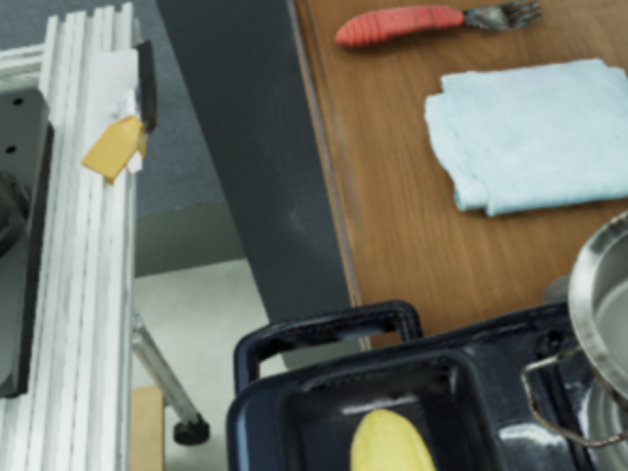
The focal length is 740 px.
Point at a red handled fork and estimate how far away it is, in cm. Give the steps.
Position in the image: (357, 32)
Edge pixels: (338, 31), (539, 10)
Size in the image = sqrt((539 - 338)^2 + (31 - 10)^2) = 202 px
Real size: about 13.0 cm
Distance = focal length * real size / size in the image = 740 * 13.0 / 202 = 47.6 cm
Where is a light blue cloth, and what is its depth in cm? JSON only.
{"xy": [522, 156], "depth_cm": 39.6}
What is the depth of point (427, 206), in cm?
39.7
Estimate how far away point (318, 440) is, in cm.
30.6
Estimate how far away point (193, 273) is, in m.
1.284
